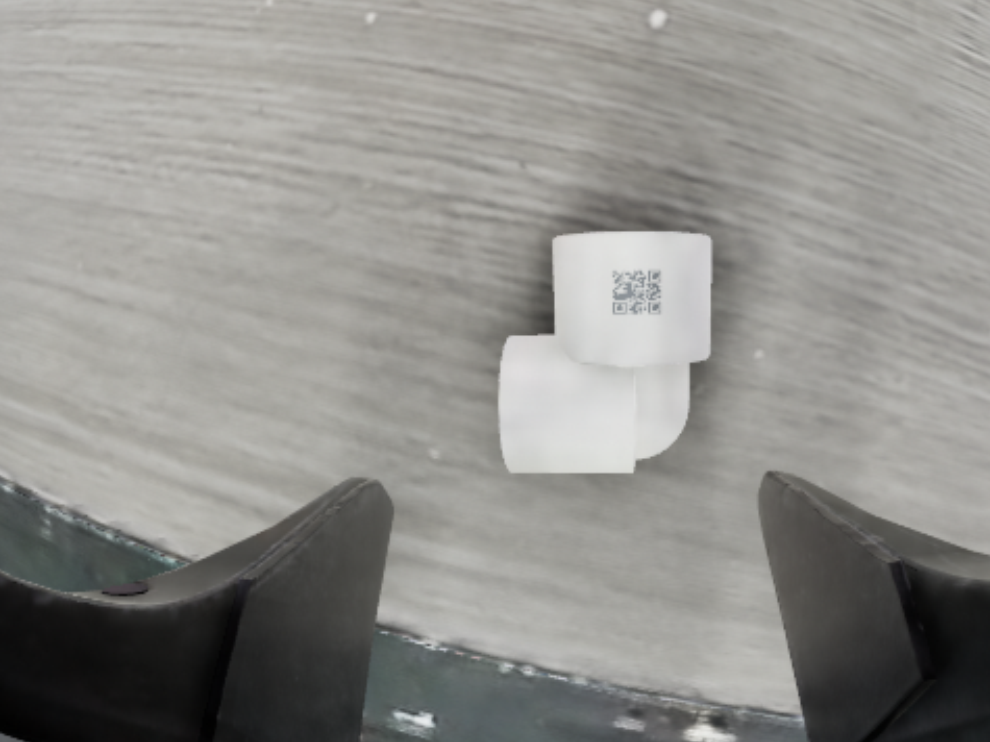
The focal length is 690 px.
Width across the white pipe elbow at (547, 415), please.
Approx. 48 mm.
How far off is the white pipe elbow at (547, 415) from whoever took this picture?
Approx. 153 mm.
